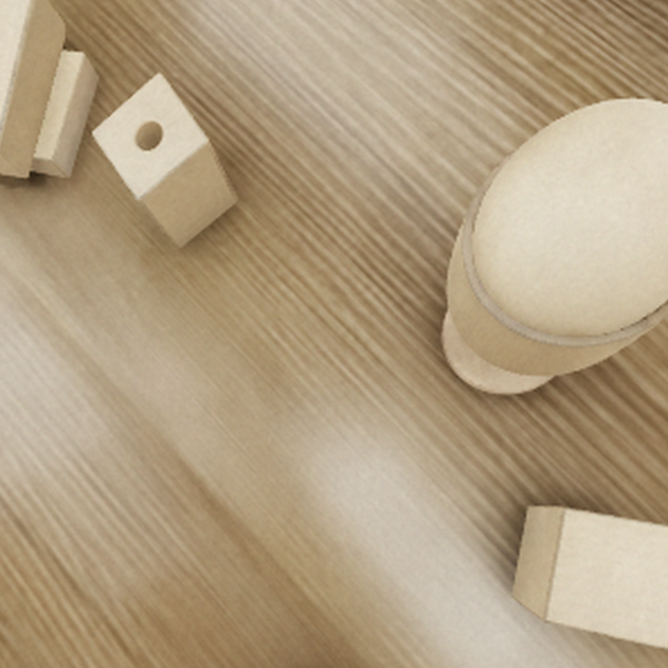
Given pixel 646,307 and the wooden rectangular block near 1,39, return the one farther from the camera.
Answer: the wooden rectangular block near 1,39
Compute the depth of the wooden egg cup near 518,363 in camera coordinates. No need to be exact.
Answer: 0.11 m
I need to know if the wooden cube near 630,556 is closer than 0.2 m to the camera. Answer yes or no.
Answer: yes
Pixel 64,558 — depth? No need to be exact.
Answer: 0.15 m
